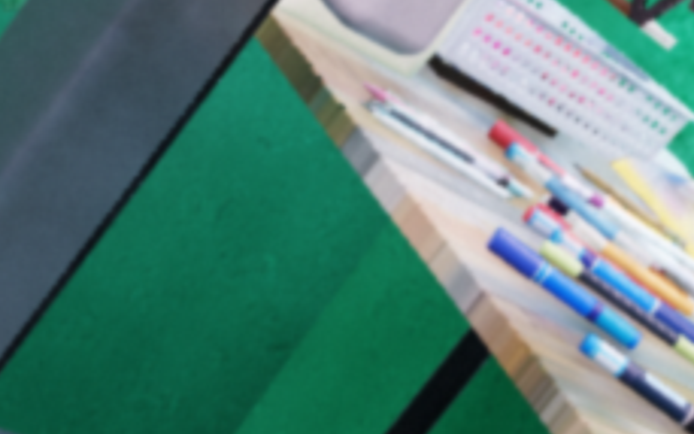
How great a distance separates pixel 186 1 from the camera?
1678 millimetres

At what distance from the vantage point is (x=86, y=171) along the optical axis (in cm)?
172.7

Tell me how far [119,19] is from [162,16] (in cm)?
3.1

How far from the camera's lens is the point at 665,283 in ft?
6.443

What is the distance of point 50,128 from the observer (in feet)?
5.542

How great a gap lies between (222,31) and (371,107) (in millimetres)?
242

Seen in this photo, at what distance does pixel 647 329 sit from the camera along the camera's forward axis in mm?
1918

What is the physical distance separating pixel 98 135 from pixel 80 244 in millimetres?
95

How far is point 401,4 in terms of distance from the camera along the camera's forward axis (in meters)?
1.725

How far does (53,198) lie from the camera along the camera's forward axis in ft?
5.667

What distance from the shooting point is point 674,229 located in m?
2.219

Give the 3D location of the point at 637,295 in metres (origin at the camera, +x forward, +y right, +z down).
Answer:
(1.945, 0.232, 0.063)

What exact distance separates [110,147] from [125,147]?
0.012 meters

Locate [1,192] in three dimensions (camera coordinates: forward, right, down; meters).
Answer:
(1.703, -0.240, -0.017)

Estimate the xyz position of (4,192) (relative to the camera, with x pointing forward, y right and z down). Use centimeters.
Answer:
(170.4, -23.8, -1.7)

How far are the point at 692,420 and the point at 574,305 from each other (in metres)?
0.137

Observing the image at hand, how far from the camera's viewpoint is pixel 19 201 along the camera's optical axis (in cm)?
171.5

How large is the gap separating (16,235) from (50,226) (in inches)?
0.98
